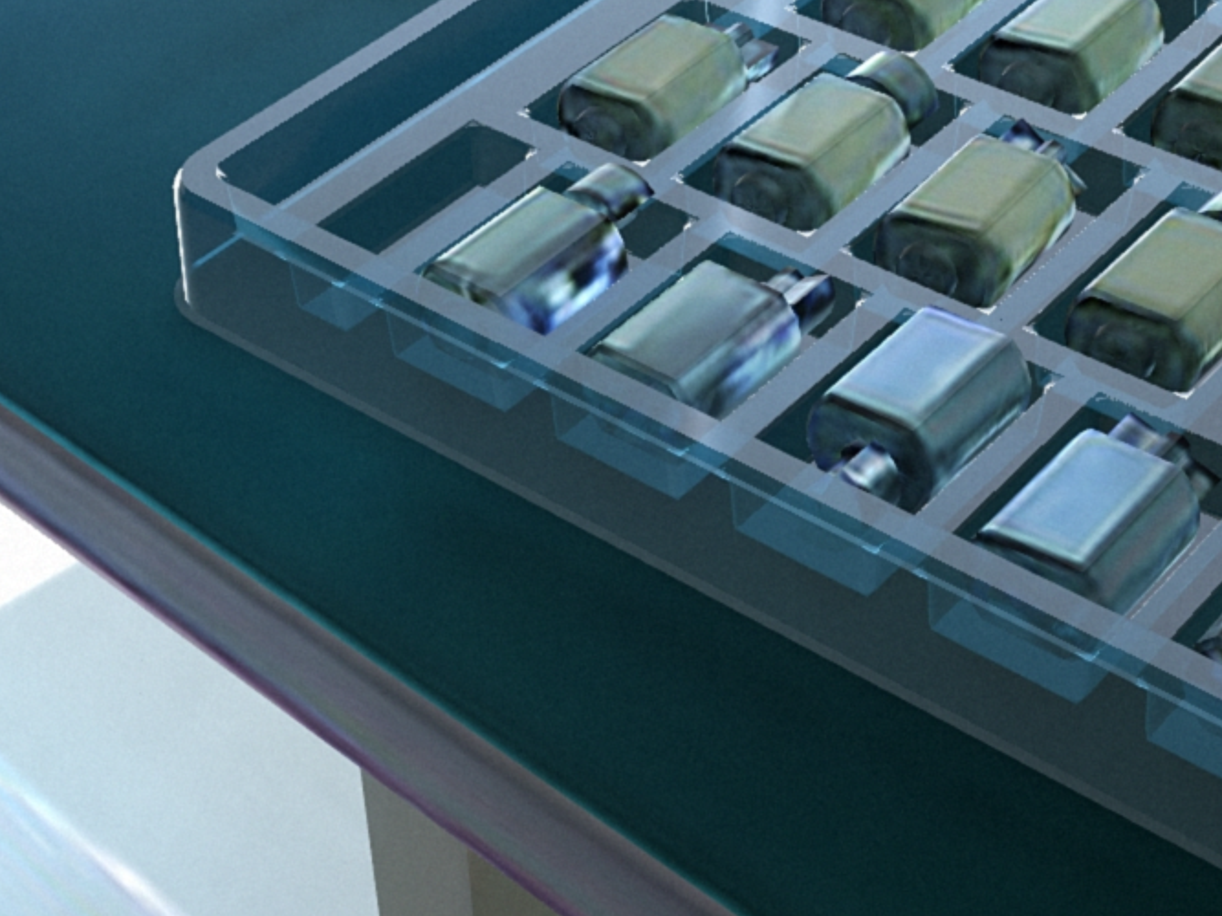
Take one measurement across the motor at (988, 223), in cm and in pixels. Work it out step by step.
Actual size: about 2.0 cm
Edge pixels: (936, 170), (1030, 267)
Size in the image = sqrt((1030 - 936)^2 + (267 - 170)^2) = 135 px
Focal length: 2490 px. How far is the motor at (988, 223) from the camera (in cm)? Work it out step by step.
Distance = focal length * actual size / size in the image = 2490 * 2.0 / 135 = 36.9 cm
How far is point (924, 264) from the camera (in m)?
0.354
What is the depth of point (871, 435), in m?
0.323
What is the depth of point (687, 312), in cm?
34.0
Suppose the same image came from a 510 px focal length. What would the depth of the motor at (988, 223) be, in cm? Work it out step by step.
Distance = focal length * actual size / size in the image = 510 * 2.0 / 135 = 7.6 cm
